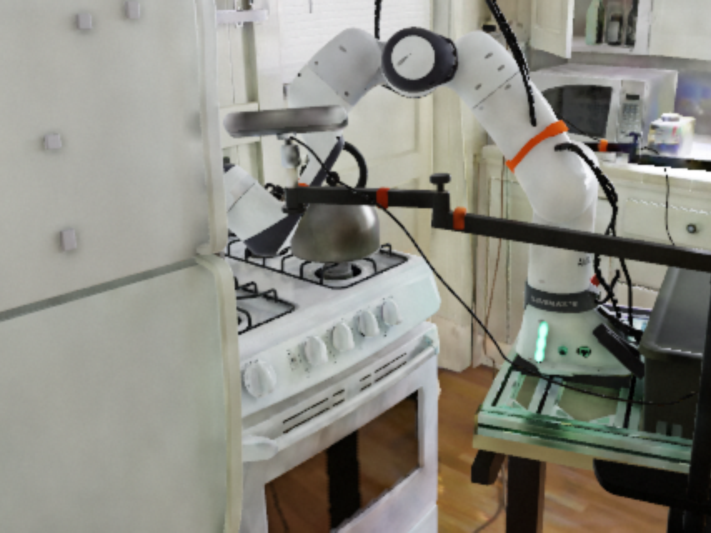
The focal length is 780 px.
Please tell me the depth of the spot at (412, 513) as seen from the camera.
1.76 m
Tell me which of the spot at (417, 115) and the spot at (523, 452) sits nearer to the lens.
The spot at (523, 452)
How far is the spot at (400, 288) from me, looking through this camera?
1.59 m
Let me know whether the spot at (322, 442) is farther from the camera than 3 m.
No
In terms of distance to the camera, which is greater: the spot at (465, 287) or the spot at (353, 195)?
The spot at (465, 287)
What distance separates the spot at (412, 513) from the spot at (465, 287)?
1.36 m
